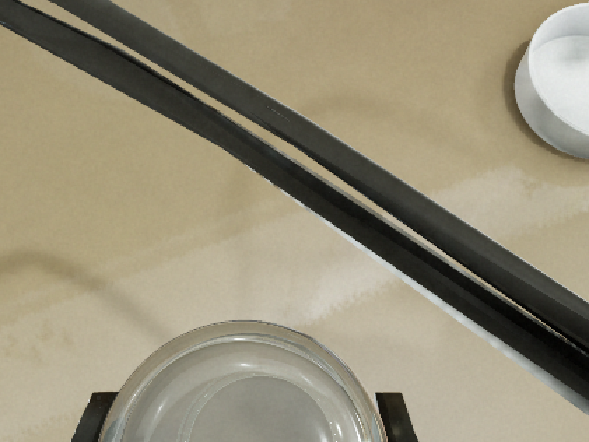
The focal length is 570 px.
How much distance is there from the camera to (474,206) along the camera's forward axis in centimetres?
27.7

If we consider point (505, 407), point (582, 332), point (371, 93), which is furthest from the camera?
point (371, 93)

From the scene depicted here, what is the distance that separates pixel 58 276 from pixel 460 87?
218mm

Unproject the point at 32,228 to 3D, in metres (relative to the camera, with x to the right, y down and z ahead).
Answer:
(-0.123, 0.004, 0.261)

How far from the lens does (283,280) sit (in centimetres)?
25.9

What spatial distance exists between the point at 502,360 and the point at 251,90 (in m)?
0.23

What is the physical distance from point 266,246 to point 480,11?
0.17 m

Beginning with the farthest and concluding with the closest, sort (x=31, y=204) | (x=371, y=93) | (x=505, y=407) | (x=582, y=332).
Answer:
(x=371, y=93) > (x=31, y=204) > (x=505, y=407) > (x=582, y=332)

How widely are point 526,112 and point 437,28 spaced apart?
67 millimetres

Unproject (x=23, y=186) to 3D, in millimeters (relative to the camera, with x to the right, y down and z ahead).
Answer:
(-130, -16, 269)

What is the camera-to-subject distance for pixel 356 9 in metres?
0.32

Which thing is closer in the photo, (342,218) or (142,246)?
(342,218)

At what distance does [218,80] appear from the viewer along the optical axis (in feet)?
0.20

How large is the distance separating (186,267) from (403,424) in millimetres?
149

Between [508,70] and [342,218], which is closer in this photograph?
[342,218]

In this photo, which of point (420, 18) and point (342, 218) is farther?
point (420, 18)

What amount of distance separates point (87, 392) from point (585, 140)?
0.25 metres

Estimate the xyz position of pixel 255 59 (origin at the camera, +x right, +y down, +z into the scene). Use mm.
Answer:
(-21, -83, 301)

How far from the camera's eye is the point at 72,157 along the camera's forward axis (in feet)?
0.91

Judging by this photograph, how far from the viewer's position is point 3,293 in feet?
0.82

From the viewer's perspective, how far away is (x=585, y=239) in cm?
27.3

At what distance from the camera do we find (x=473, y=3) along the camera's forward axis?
1.049ft

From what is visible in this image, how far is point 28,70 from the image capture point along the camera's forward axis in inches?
11.51
